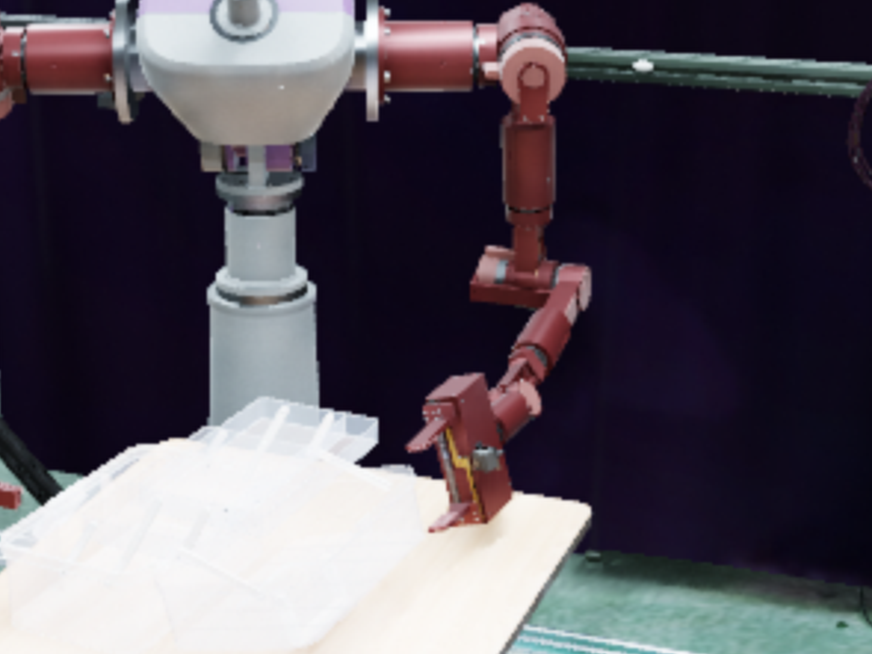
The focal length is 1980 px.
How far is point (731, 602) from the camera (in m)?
3.507
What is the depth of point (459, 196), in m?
3.601
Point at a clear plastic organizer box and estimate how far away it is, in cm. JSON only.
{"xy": [116, 572], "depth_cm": 209.3}
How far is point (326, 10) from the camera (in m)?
2.575
